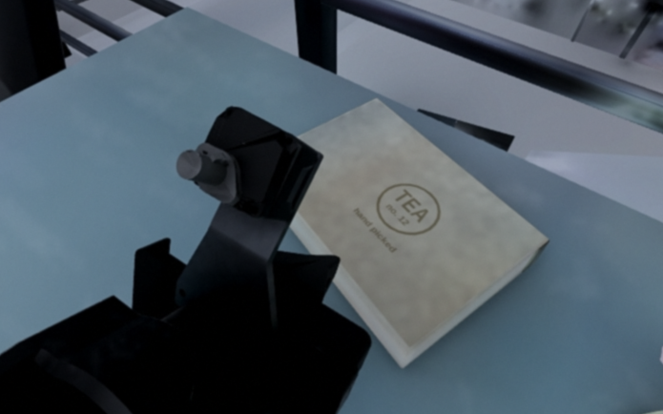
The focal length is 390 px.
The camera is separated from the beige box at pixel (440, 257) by 30.4 cm.
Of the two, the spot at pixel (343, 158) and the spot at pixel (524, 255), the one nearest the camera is the spot at pixel (524, 255).
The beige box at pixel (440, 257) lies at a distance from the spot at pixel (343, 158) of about 12.9 cm.
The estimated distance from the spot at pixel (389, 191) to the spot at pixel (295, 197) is 23.0 cm.
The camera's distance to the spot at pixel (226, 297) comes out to 13.8 cm.
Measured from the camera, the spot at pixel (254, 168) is 10.6 cm away.
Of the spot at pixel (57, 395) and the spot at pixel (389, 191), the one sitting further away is the spot at pixel (389, 191).
